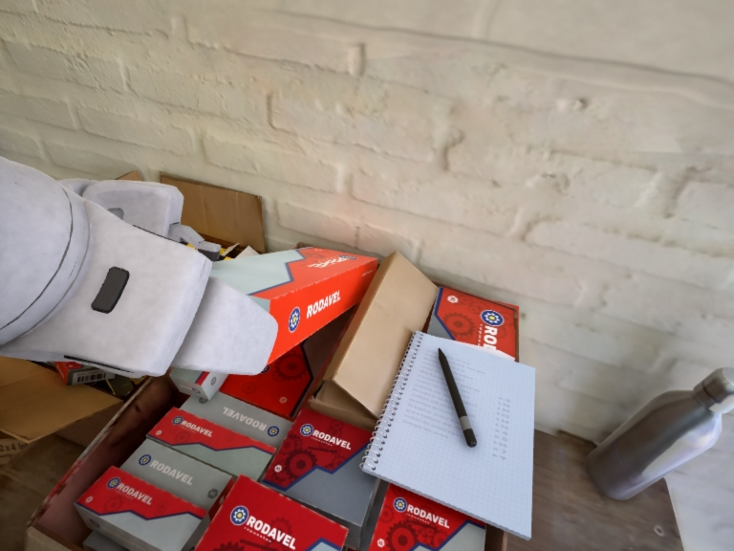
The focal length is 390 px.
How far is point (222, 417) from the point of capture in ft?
1.531

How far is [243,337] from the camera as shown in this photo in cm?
22.8

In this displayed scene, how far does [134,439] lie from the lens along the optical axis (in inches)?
17.28

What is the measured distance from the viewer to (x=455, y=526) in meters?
0.377

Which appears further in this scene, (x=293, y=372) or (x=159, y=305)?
(x=293, y=372)

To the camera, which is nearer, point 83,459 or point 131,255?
point 131,255

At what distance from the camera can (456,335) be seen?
0.555m

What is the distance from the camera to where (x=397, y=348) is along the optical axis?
0.515m

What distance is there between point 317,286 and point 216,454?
8.47 inches

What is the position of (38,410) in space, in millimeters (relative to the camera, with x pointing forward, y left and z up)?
(438, 368, -151)

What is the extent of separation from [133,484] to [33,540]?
0.078 m

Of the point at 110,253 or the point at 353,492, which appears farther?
the point at 353,492

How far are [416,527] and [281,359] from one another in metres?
0.270

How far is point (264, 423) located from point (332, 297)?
17.0cm

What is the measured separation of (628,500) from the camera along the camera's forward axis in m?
0.690

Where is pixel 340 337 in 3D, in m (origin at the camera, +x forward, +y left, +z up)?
(0.599, 0.040, -0.094)

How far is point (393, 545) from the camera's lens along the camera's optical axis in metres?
0.359
